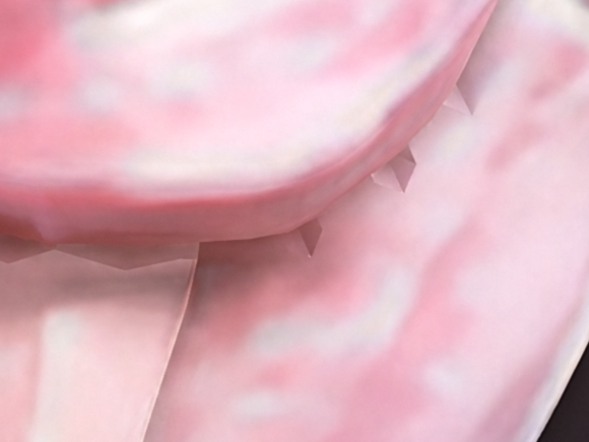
- Where along the depth axis is the surface at (442, 427), counting from the camera (centimeters)?
- approx. 19.5cm
- Identify the one closer to the camera: the surface at (493, 305) or the surface at (145, 73).
- the surface at (145, 73)
- Which sits closer to the camera, the surface at (462, 415) or the surface at (70, 3), in this frame?
- the surface at (70, 3)
- Out of the surface at (97, 152) and the surface at (191, 351), which one is the farther away?
- the surface at (191, 351)
- Measure how far the surface at (191, 351) and the surface at (442, 427) are from each other. I need it in centimeters.
- approx. 3.5cm
- Can you measure the surface at (462, 415) to the surface at (145, 73) (centimeters)?
- approx. 6.6cm
